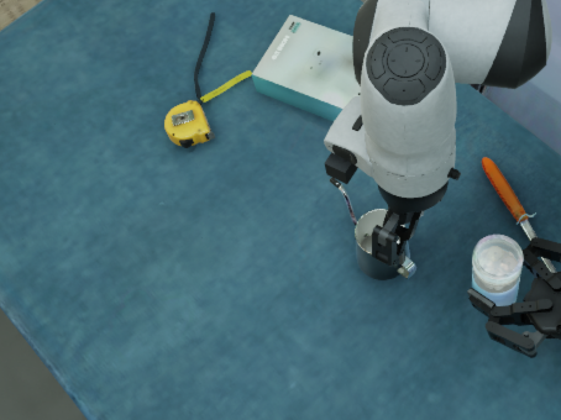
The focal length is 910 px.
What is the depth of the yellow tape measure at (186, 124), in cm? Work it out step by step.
Actual size ≈ 6.6 cm
Edge pixels: (177, 105), (195, 144)
Size in pixels = √((195 − 177)² + (144 − 105)²) = 43 px
Distance from the camera = focal length × actual size / size in pixels = 910 × 6.6 / 43 = 139.7 cm
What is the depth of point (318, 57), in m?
1.328
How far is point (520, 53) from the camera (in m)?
0.826
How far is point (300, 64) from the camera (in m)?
1.326
